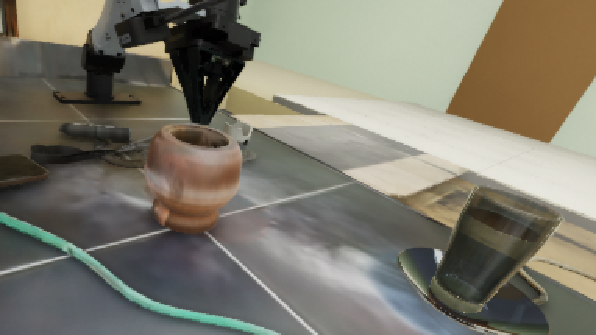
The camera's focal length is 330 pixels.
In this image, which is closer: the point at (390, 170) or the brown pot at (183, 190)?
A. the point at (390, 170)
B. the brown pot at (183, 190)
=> B
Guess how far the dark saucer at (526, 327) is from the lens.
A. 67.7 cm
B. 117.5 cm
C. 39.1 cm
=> C
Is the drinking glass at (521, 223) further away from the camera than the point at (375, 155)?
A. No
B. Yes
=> A
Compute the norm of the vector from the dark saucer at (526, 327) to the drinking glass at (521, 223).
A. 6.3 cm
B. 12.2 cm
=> B
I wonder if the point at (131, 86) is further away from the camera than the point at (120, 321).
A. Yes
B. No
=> A
